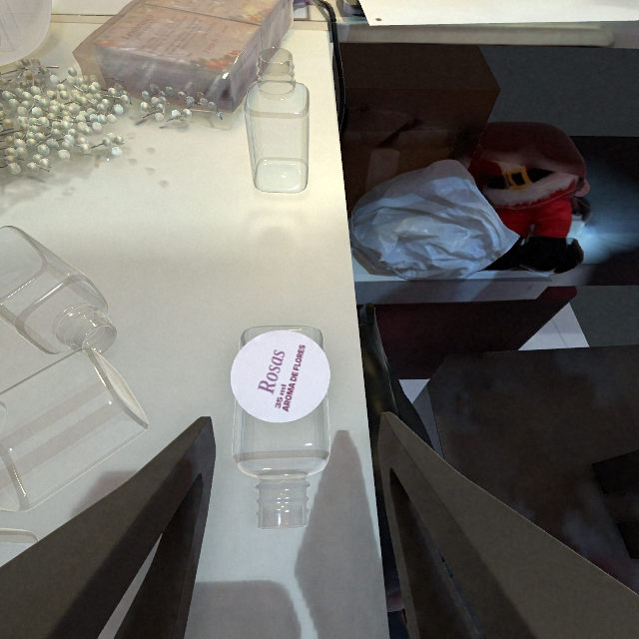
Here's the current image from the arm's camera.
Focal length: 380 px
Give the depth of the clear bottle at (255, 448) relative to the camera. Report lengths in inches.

4.1

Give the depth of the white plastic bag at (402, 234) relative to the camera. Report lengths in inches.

22.5

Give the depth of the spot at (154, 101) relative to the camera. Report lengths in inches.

8.9

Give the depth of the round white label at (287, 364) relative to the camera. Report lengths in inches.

4.6

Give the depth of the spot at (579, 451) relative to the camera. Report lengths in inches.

27.4

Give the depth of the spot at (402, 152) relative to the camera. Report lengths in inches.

23.2

